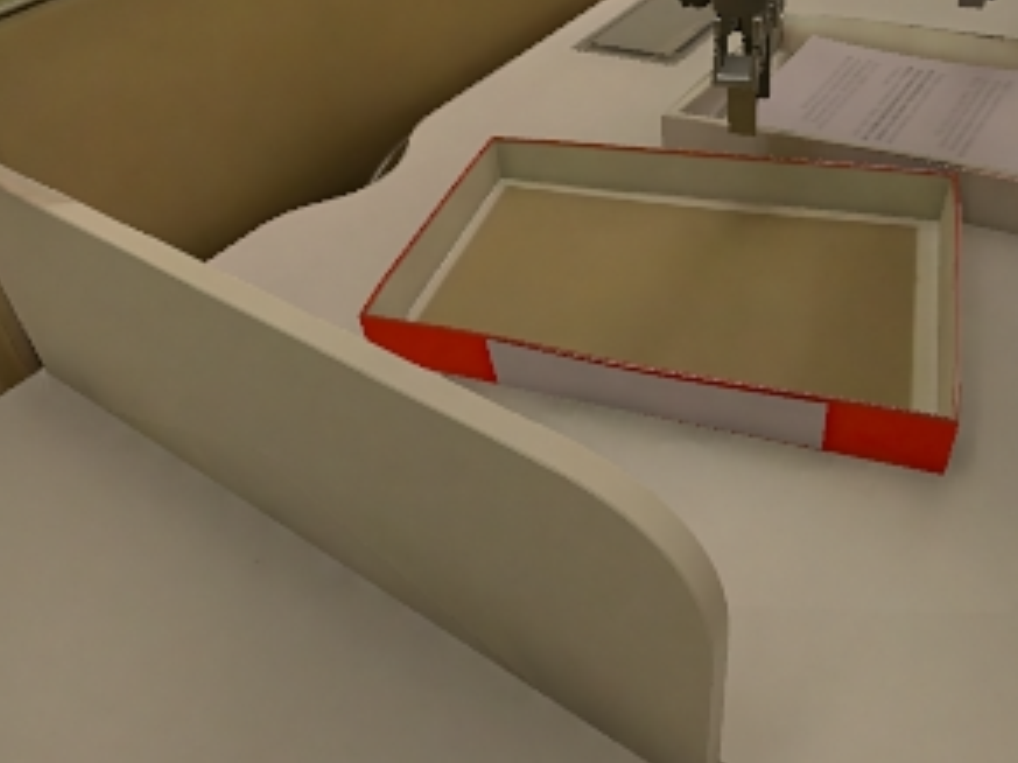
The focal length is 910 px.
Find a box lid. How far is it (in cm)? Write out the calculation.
Pixel: (617, 271)
Endpoints: (427, 219), (961, 326)
Apparent size = sqrt((961 - 427)**2 + (326 - 219)**2) = 545 px
Real size ~ 39.7 cm
Depth = focal length * real size / apparent size = 910 * 39.7 / 545 = 66.3 cm
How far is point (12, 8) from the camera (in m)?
0.666
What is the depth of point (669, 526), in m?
0.329
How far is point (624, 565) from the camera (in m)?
0.344
